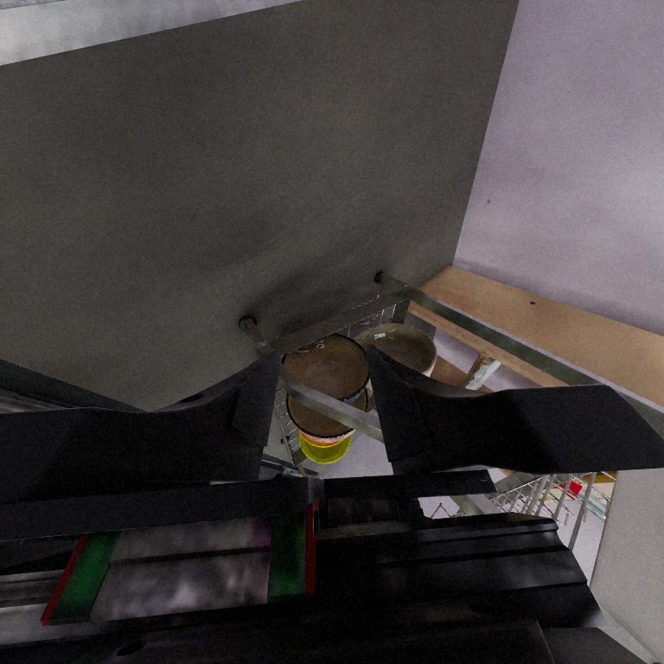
Query: hey which is further back, the surface at <39, 555> or the surface at <118, 387>
[a] the surface at <118, 387> [b] the surface at <39, 555>
Result: a
Query: Which of the surface at <367, 28> or the surface at <404, 65> is the shorter distance from the camera?
[a] the surface at <404, 65> [b] the surface at <367, 28>
Result: b
Query: I need to know if the surface at <312, 44> is closer than 8 cm to the camera.
[a] Yes [b] No
Result: b
Query: Let me check the distance from the surface at <118, 387> to the surface at <383, 133>.
[a] 44.6 cm [b] 64.1 cm
Result: a
Query: Tell me if the surface at <267, 81> is beyond 10 cm from the camera.
[a] Yes [b] No
Result: a
Query: What is the depth value of the surface at <383, 133>?
[a] 25.3 cm [b] 37.9 cm [c] 56.8 cm
Result: a
